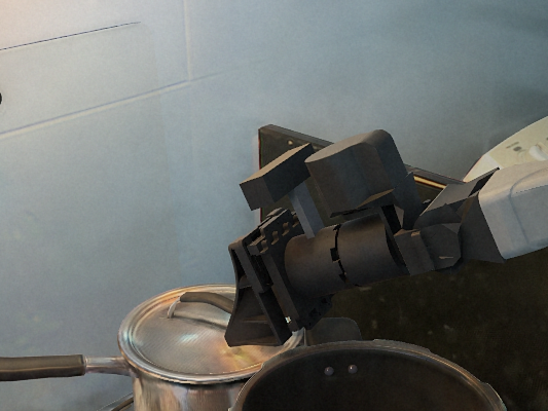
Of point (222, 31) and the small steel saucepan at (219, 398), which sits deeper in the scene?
point (222, 31)
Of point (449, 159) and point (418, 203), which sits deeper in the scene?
point (449, 159)
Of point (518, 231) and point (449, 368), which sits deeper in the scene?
point (449, 368)
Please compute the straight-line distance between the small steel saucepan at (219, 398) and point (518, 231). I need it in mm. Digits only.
326
